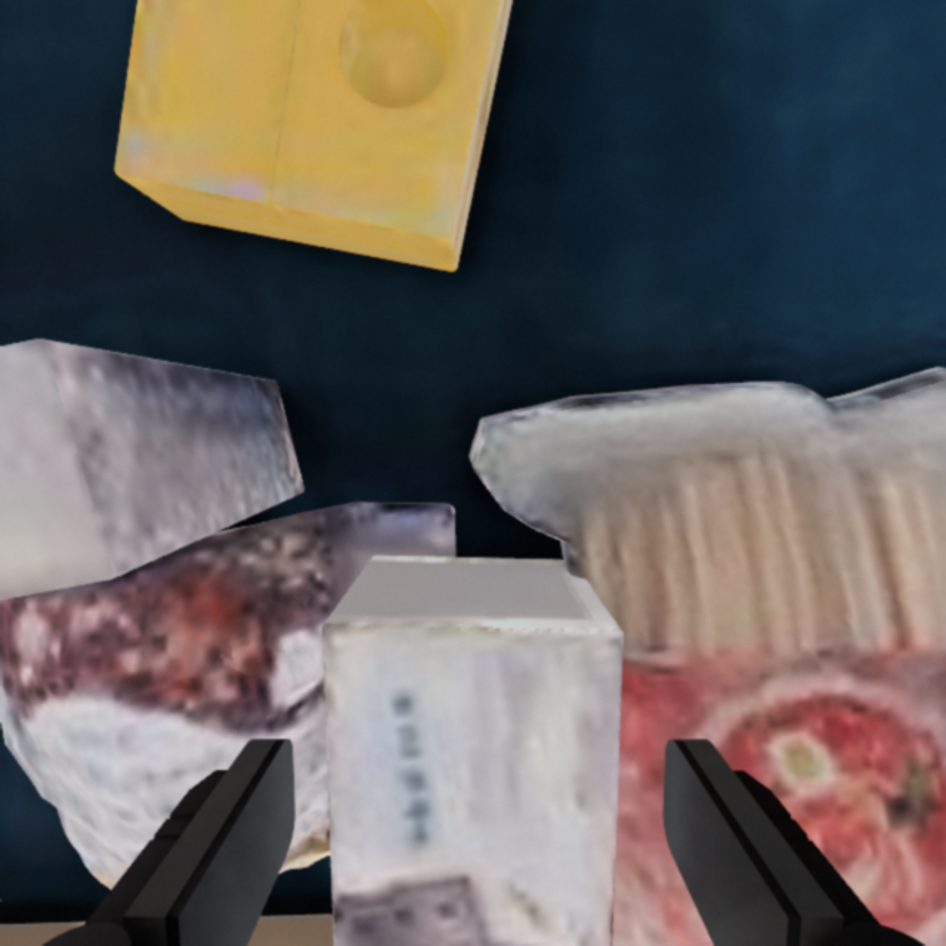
For the arm to point straight at the spot at [240, 22], its up/down shift in the gripper's own frame is 0.15 meters up.
The move that takes the tool tip to the spot at [704, 559], in its own frame, is 0.05 meters right, 0.04 meters up and 0.02 meters forward.
Measured from the fingertips in the gripper frame, the spot at [102, 79] lies 0.09 meters left, 0.15 meters up and 0.04 meters forward.
With respect to the fingers, the spot at [240, 22] is located on the left.
